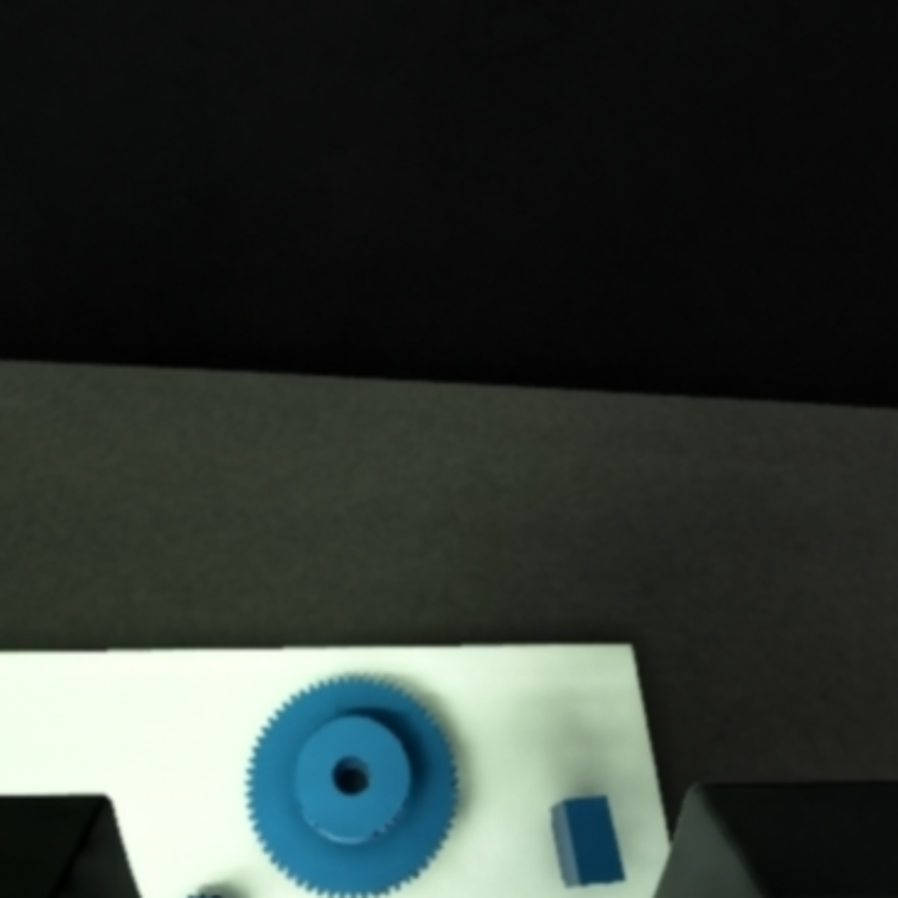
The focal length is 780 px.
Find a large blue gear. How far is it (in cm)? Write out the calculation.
Position in the image: (284, 804)
Endpoints: (329, 678), (372, 895)
Size in the image = sqrt((372 - 329)**2 + (895 - 678)**2) = 221 px
Real size ~ 6.1 cm
Distance = focal length * real size / size in the image = 780 * 6.1 / 221 = 21.5 cm
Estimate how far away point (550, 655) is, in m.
0.26
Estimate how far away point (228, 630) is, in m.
0.27
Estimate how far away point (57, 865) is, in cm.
4.3
